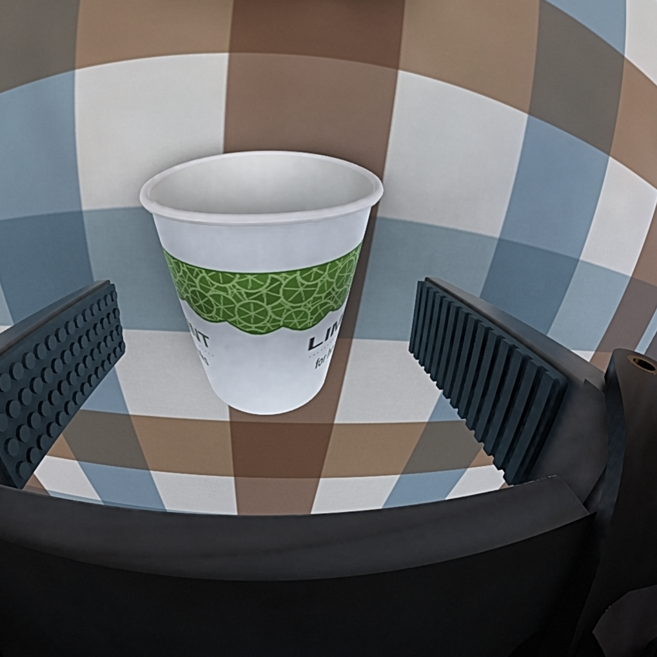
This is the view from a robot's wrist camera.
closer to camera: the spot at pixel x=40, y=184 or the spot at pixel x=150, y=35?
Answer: spot at pixel x=150, y=35
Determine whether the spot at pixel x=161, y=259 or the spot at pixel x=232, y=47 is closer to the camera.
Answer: spot at pixel x=232, y=47
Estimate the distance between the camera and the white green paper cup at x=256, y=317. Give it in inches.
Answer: 4
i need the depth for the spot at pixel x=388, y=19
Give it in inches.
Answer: 4
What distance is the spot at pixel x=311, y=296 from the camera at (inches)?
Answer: 4
